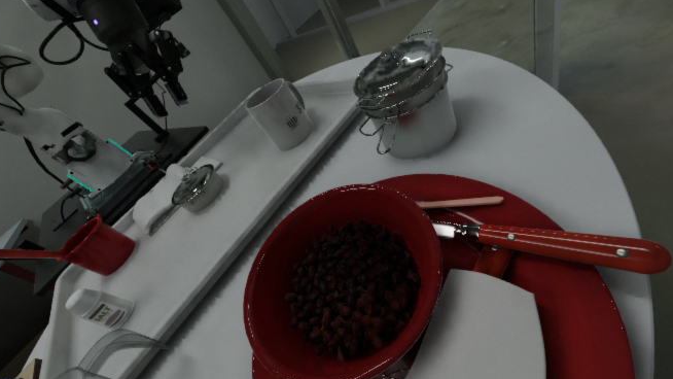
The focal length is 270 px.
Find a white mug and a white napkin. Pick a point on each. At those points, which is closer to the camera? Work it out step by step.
White mug: pixel (289, 117), depth: about 45.0 cm
White napkin: pixel (488, 329), depth: about 15.3 cm
Compare the depths: 15.3 < 45.0
Closer to the camera: white napkin
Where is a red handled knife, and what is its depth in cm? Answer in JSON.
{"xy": [618, 248], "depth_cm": 14.3}
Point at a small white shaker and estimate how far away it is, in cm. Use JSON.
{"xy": [119, 308], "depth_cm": 38.6}
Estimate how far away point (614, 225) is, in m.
0.187
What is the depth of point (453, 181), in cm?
24.9
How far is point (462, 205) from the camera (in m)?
0.227
